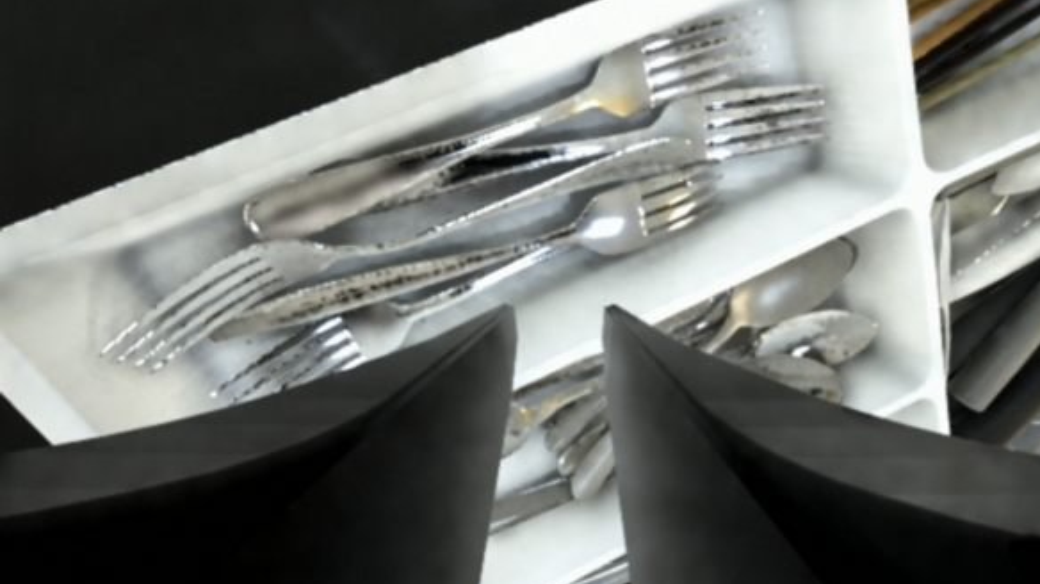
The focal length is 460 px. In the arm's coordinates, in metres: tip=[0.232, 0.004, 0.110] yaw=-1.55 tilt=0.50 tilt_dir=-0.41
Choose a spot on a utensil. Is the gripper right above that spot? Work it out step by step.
Utensil: pixel (1017, 251)
Spot straight below the gripper: (516, 228)
Error right in the image ≈ 0.228 m
Error up in the image ≈ -0.019 m
Image right, in the arm's axes = (cos(yaw), sin(yaw)) = (cos(-1.55), sin(-1.55)) = (0.021, -1.000)
Image up, in the arm's axes = (-sin(yaw), cos(yaw)) = (1.000, 0.021)
Move = error right * image right + error up * image up = 0.228 * (0.021, -1.000) + (-0.019) * (1.000, 0.021) = (-0.014, -0.228) m
Target = tip + move = (0.232, 0.004) + (-0.014, -0.228) = (0.218, -0.224) m
Length of the move = sqrt((-0.014)^2 + (-0.228)^2) = 0.228 m
Lined up (within 0.02 m)? 0.228 >= 0.02, so no
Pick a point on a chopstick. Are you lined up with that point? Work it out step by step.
Chopstick: pixel (964, 38)
Spot straight below the gripper: (516, 228)
Error right in the image ≈ 0.193 m
Error up in the image ≈ 0.074 m
Image right, in the arm's axes = (cos(yaw), sin(yaw)) = (cos(-1.55), sin(-1.55)) = (0.021, -1.000)
Image up, in the arm's axes = (-sin(yaw), cos(yaw)) = (1.000, 0.021)
Move = error right * image right + error up * image up = 0.193 * (0.021, -1.000) + 0.074 * (1.000, 0.021) = (0.078, -0.191) m
Target = tip + move = (0.232, 0.004) + (0.078, -0.191) = (0.310, -0.187) m
Length of the move = sqrt(0.078^2 + (-0.191)^2) = 0.206 m
Lined up (within 0.02 m)? 0.206 >= 0.02, so no
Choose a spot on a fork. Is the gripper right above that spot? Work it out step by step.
Fork: pixel (387, 324)
Spot straight below the gripper: (516, 228)
Error right in the image ≈ -0.051 m
Error up in the image ≈ -0.034 m
Image right, in the arm's axes = (cos(yaw), sin(yaw)) = (cos(-1.55), sin(-1.55)) = (0.021, -1.000)
Image up, in the arm's axes = (-sin(yaw), cos(yaw)) = (1.000, 0.021)
Move = error right * image right + error up * image up = -0.051 * (0.021, -1.000) + (-0.034) * (1.000, 0.021) = (-0.035, 0.050) m
Target = tip + move = (0.232, 0.004) + (-0.035, 0.050) = (0.197, 0.054) m
Length of the move = sqrt((-0.035)^2 + 0.050^2) = 0.061 m
Lined up (within 0.02 m)? 0.061 >= 0.02, so no
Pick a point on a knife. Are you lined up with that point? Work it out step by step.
Knife: pixel (967, 335)
Spot straight below the gripper: (516, 228)
Error right in the image ≈ 0.214 m
Error up in the image ≈ -0.060 m
Image right, in the arm's axes = (cos(yaw), sin(yaw)) = (cos(-1.55), sin(-1.55)) = (0.021, -1.000)
Image up, in the arm's axes = (-sin(yaw), cos(yaw)) = (1.000, 0.021)
Move = error right * image right + error up * image up = 0.214 * (0.021, -1.000) + (-0.060) * (1.000, 0.021) = (-0.056, -0.215) m
Target = tip + move = (0.232, 0.004) + (-0.056, -0.215) = (0.176, -0.211) m
Length of the move = sqrt((-0.056)^2 + (-0.215)^2) = 0.222 m
Lined up (within 0.02 m)? 0.222 >= 0.02, so no
